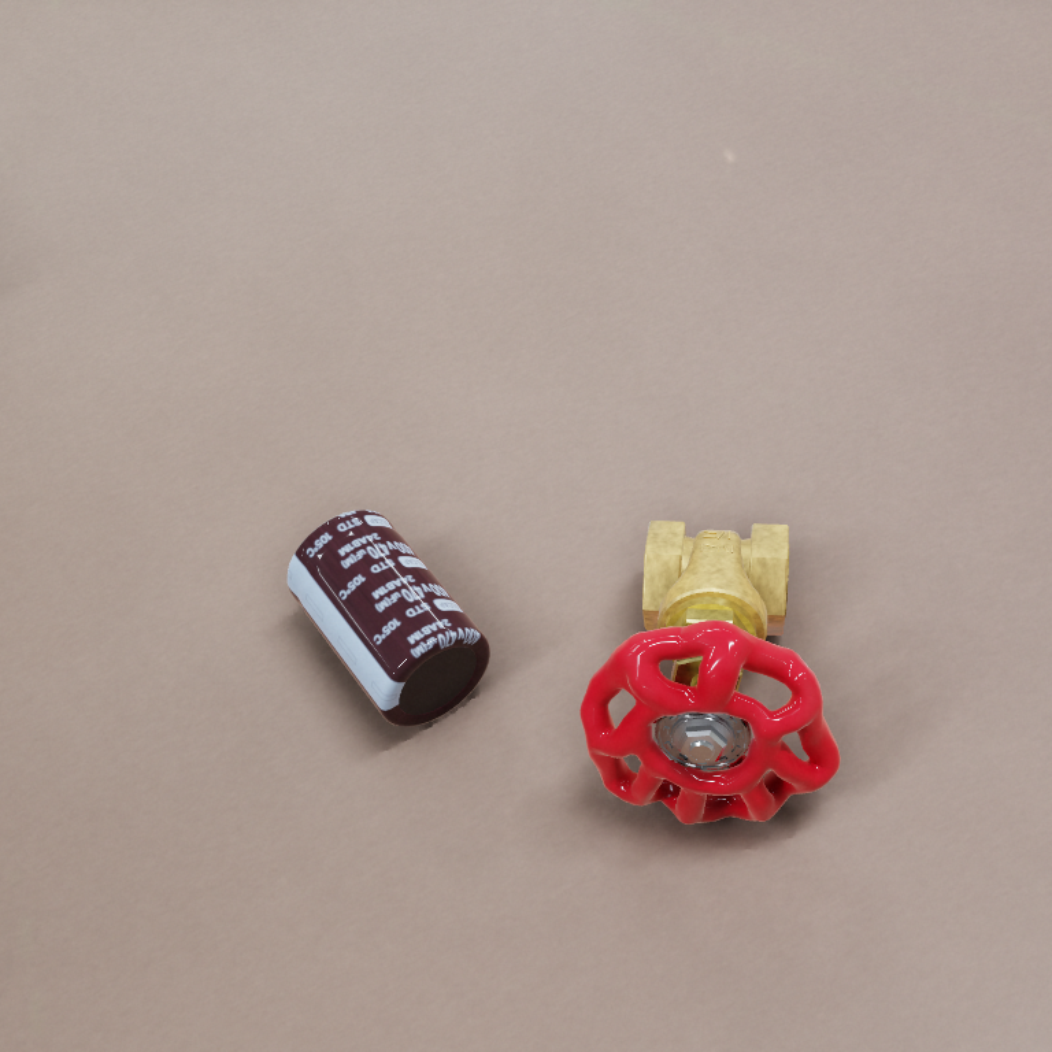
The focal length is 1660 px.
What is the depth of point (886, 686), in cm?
38.4
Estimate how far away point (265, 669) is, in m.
0.410
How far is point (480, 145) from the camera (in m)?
0.515
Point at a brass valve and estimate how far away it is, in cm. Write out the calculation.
Pixel: (691, 611)
Edge pixels: (661, 520), (728, 817)
Apparent size = √((728 − 661)² + (817 − 520)²) = 304 px
True size ≈ 7.1 cm
Depth = focal length × true size / apparent size = 1660 × 7.1 / 304 = 38.8 cm
